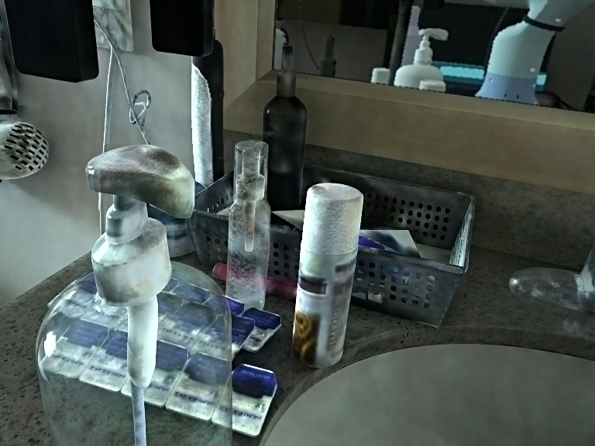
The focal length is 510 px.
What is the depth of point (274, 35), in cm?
51.2
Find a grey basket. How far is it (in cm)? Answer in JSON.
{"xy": [443, 266], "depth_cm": 35.7}
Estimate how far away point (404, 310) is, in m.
0.39
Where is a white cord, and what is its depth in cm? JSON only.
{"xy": [110, 86], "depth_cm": 57.2}
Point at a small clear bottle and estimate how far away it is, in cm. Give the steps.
Position in the image: (252, 232)
Opposite edges: (227, 255), (268, 256)
Apparent size = sqrt((268 - 227)^2 + (256 - 255)^2) = 41 px
Real size ≈ 2.9 cm
Distance from the camera = focal length * real size / apparent size = 510 * 2.9 / 41 = 36.1 cm
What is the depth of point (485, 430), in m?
0.44
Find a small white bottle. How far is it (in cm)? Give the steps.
Position in the image: (328, 333)
Opposite edges: (296, 303), (348, 308)
Apparent size = sqrt((348 - 296)^2 + (308 - 303)^2) = 52 px
Real size ≈ 3.4 cm
Distance from the camera = focal length * real size / apparent size = 510 * 3.4 / 52 = 33.3 cm
